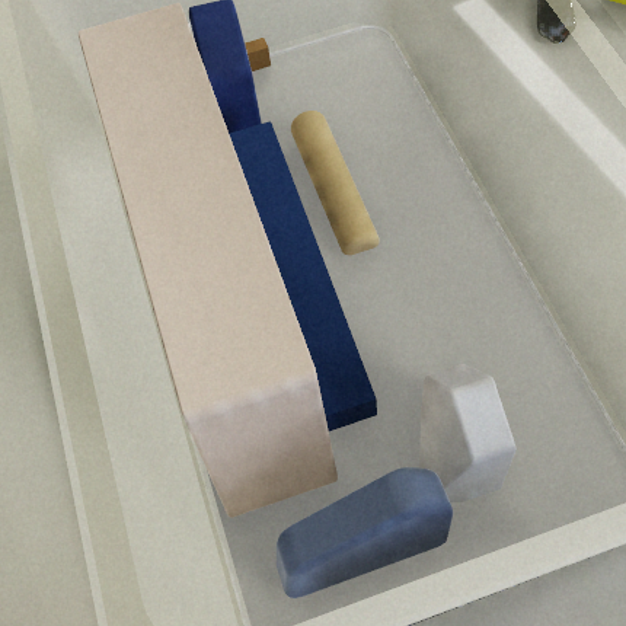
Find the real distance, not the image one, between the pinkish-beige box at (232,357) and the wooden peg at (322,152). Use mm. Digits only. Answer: 152
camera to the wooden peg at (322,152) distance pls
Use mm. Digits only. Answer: 394
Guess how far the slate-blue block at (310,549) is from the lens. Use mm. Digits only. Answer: 272
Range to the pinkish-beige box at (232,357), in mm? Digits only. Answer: 276
